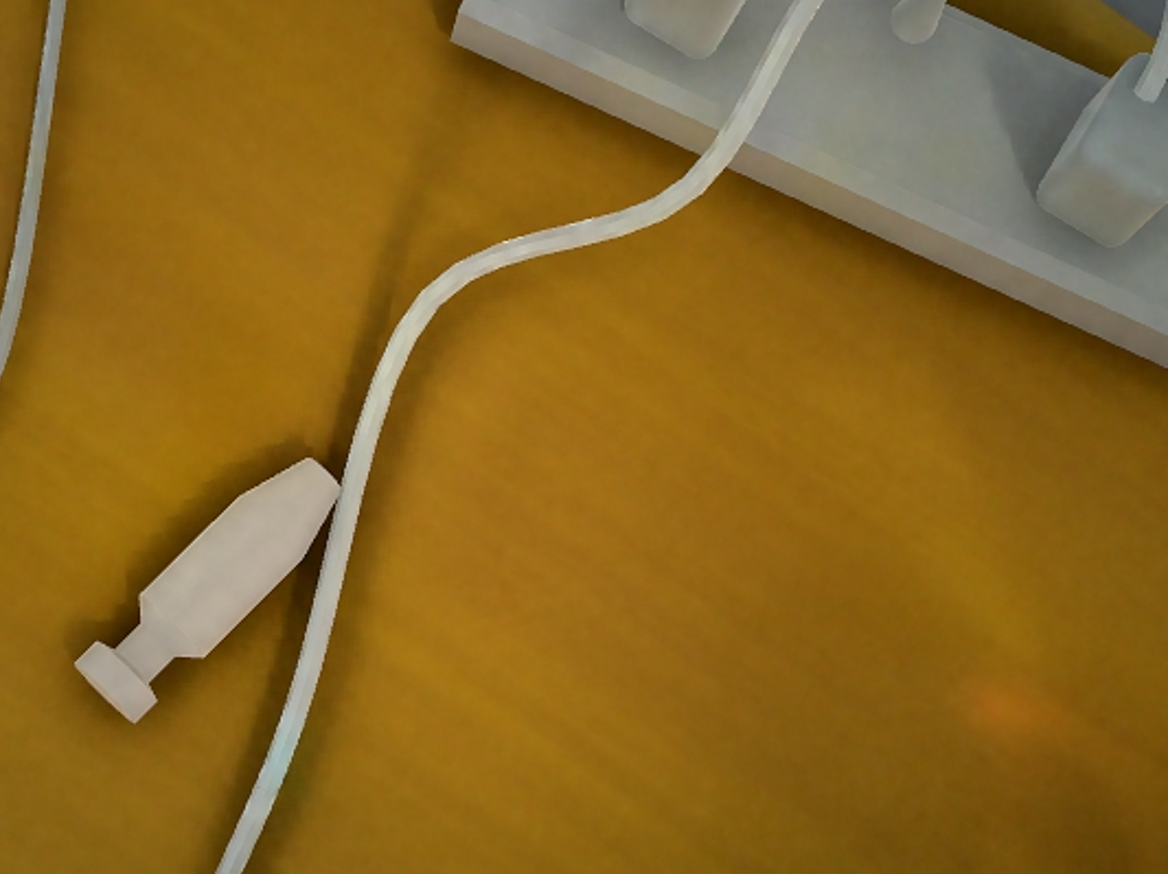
> Next: overall length of the white plug @ x=231, y=564. I need it in centimetres. Format: JSON
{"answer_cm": 6.7}
> Looking at the white plug @ x=231, y=564, how wide is it? I need it in centimetres. Format: JSON
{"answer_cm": 1.9}
> Give the 3D distance separating the white plug @ x=231, y=564 and the white charging cable @ x=671, y=198. I need it in centimetres. Format: JSON
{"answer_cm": 12.4}
